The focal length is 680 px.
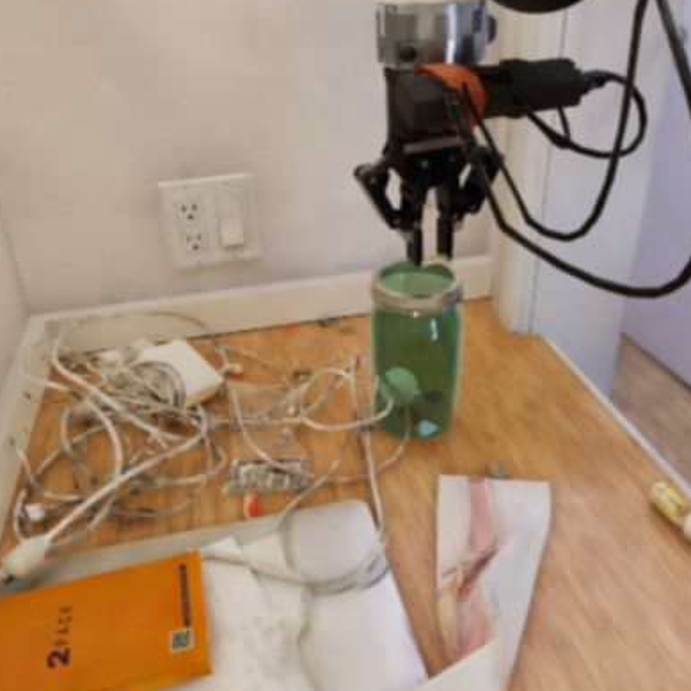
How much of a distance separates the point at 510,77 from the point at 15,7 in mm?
510

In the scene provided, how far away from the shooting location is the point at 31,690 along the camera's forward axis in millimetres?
455

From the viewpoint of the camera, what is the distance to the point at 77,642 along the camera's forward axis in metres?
0.482

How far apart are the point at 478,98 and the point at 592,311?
49.0 centimetres

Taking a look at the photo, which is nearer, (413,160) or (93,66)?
(413,160)

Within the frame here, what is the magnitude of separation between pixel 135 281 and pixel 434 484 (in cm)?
44.5

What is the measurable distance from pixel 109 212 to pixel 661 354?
1808 mm

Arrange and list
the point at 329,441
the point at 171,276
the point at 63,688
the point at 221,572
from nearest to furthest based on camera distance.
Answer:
1. the point at 63,688
2. the point at 221,572
3. the point at 329,441
4. the point at 171,276

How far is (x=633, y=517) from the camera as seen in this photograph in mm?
607

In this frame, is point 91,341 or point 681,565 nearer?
point 681,565

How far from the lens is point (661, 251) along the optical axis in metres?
1.991

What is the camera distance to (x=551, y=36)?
2.217 feet

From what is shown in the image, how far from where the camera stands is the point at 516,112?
479 millimetres

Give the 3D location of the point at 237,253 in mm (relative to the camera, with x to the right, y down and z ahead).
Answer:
(-135, -117, 847)

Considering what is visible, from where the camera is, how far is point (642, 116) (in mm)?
514

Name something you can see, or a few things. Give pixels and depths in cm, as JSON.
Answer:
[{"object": "orange rectangular case", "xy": [48, 659], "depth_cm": 47.2}, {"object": "tangled white cables", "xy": [23, 556], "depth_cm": 52.8}, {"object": "white square adapter", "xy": [183, 359], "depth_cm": 75.1}, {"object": "white wall plate", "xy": [182, 226], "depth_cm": 81.1}, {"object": "green glass jar", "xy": [418, 336], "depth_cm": 62.6}]

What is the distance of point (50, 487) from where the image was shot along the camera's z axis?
660 mm

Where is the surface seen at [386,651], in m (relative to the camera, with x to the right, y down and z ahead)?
(0.029, 0.210, 0.492)
